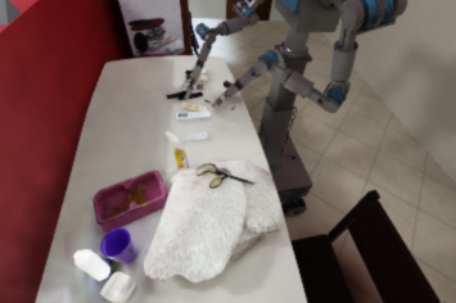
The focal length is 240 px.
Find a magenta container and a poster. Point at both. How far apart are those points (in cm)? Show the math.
Magenta container: pixel (158, 194), depth ≈ 100.9 cm
Poster: pixel (161, 27), depth ≈ 177.8 cm
Difference across the image ≈ 108.2 cm
Depth difference = 177.8 - 100.9 = 76.9 cm
Straight-line distance = √(difference across the image² + depth difference²) = √(108.2² + 76.9²) = 132.7 cm
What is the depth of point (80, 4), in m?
1.338
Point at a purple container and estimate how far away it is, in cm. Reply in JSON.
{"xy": [120, 243], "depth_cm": 83.9}
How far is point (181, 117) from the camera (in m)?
1.345
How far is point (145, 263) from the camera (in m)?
0.770
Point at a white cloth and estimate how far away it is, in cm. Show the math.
Pixel: (199, 235)
Edges: (160, 217), (236, 242)
Apparent span = √((236 - 160)² + (242 - 217)²) = 80 px
True span ≈ 29.0 cm
Depth = focal length × true span / apparent span = 240 × 29.0 / 80 = 87.0 cm
